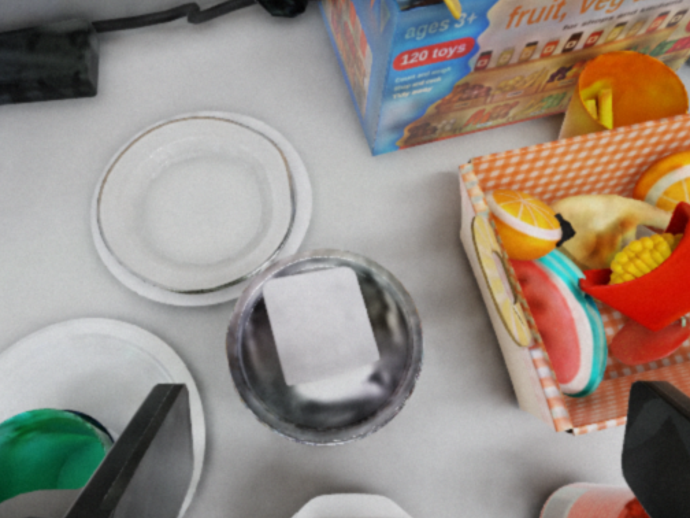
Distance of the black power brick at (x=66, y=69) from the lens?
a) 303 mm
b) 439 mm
b
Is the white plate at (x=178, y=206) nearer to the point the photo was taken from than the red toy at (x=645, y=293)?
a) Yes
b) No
b
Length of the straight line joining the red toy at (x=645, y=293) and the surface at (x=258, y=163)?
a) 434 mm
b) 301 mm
b
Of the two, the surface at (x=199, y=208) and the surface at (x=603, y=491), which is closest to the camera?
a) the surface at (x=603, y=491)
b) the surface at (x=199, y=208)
a
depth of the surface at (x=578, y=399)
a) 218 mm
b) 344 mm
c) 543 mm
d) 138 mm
b
